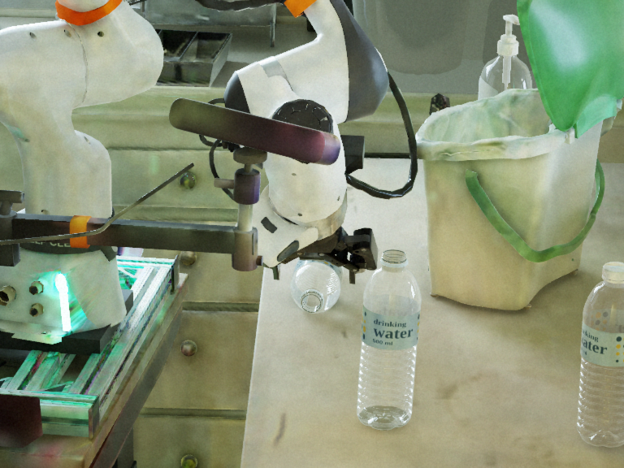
Operator: What's the distance from my viewpoint to the clear water bottle located at 393,297 in m?
Robot: 2.04m
Operator: Estimate the distance between the camera and the spot at 437,259. [m]
Robot: 2.42m
Operator: Give me the direct distance from the clear water bottle located at 393,297 to the spot at 335,316. [m]
Robot: 0.35m
Operator: Estimate how far from the lens the spot at 197,364 is. [m]
Robot: 3.47m
